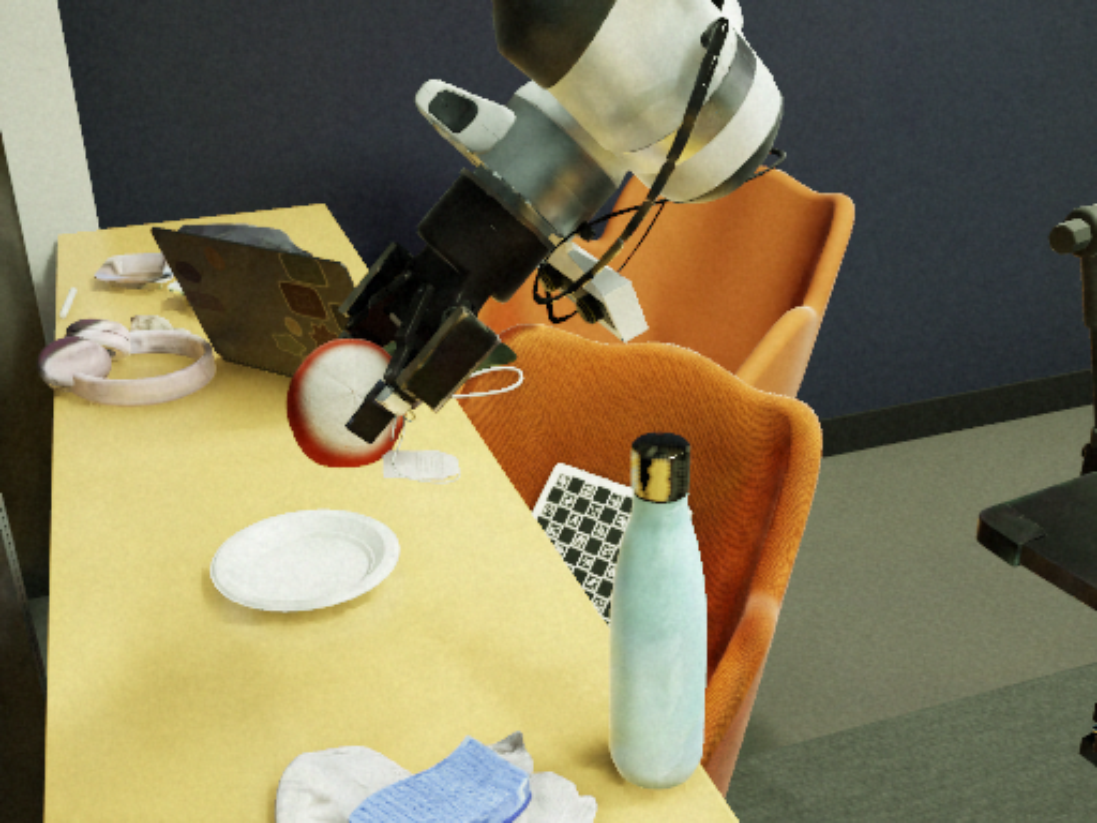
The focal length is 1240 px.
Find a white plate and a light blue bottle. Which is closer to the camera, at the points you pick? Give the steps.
White plate: at (361, 551), depth ≈ 118.2 cm
Light blue bottle: at (671, 697), depth ≈ 84.6 cm
Depths: 84.6 < 118.2
Answer: light blue bottle
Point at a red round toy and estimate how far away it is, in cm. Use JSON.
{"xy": [343, 388], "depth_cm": 75.9}
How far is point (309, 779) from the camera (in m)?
0.876
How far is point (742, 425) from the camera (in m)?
1.381
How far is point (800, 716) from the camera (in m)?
2.084
